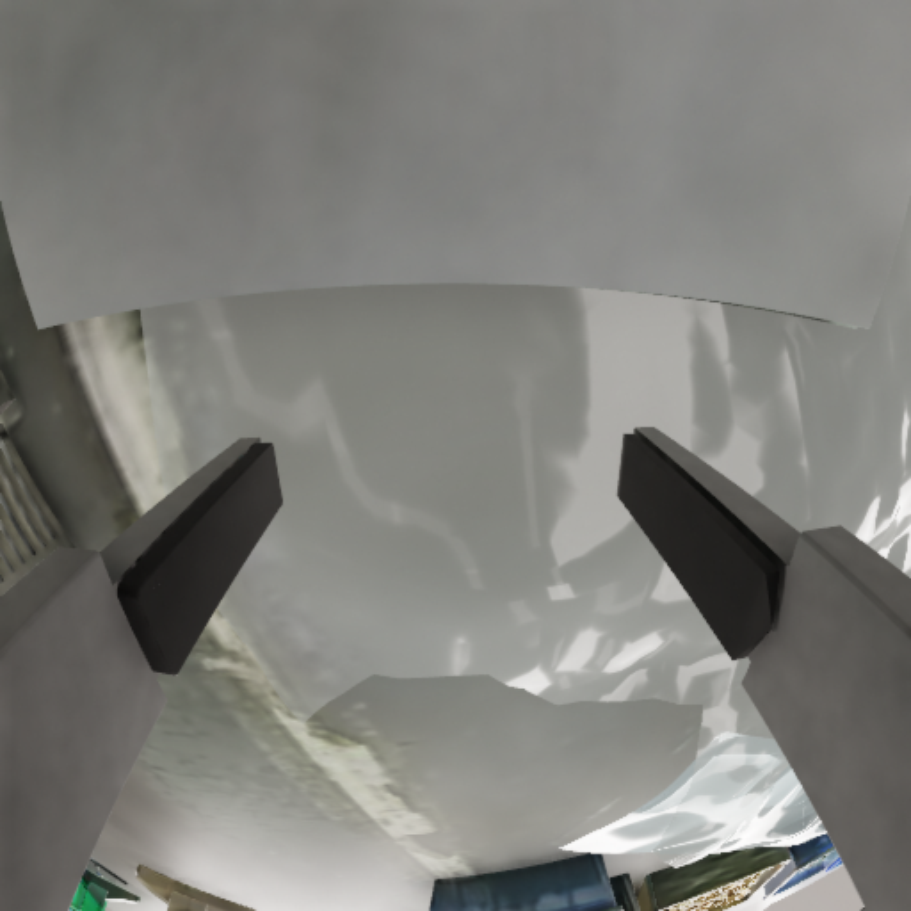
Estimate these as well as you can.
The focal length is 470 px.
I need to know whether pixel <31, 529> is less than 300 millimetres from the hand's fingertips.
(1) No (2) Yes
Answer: 2
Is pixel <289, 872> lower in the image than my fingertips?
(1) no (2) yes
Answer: 2
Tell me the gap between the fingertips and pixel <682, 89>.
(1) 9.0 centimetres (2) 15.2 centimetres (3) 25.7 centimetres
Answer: 1
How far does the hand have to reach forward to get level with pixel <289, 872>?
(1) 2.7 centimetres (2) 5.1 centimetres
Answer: 2
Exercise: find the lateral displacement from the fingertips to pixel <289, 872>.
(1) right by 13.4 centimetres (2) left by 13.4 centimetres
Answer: 2
